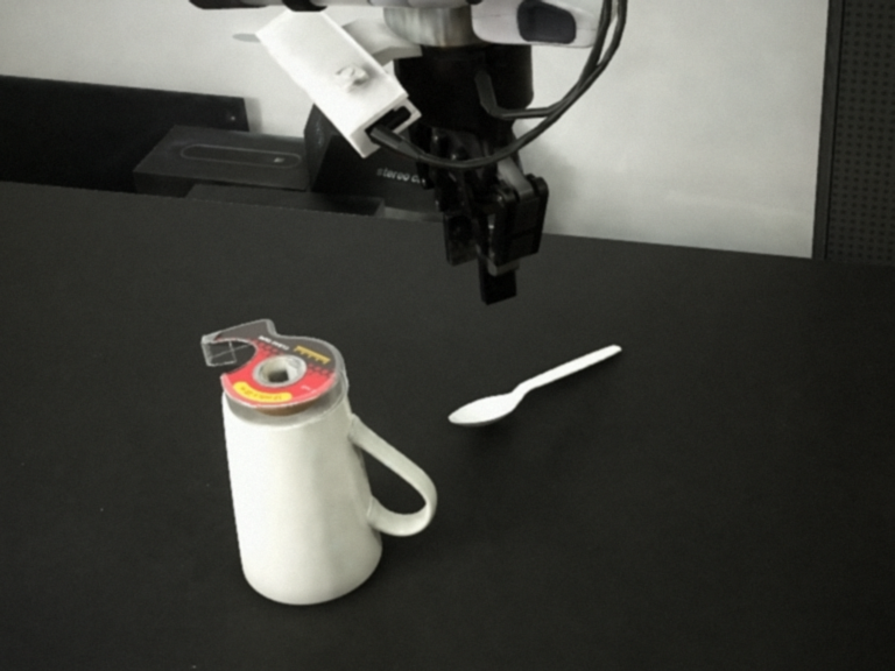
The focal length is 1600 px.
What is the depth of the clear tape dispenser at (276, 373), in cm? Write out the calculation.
Actual span ≈ 6.8 cm
Edge pixels: (223, 389), (341, 355)
Apparent span = √((341 - 223)² + (389 - 355)²) = 123 px
Distance from the camera = focal length × actual span / apparent span = 1600 × 6.8 / 123 = 88.5 cm
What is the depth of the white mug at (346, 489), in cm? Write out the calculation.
Actual span ≈ 11.4 cm
Edge pixels: (233, 502), (430, 480)
Apparent span = √((430 - 233)² + (502 - 480)²) = 198 px
Distance from the camera = focal length × actual span / apparent span = 1600 × 11.4 / 198 = 92.1 cm
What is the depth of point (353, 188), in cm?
158.7
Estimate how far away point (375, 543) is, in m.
0.95
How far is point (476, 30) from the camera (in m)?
0.84
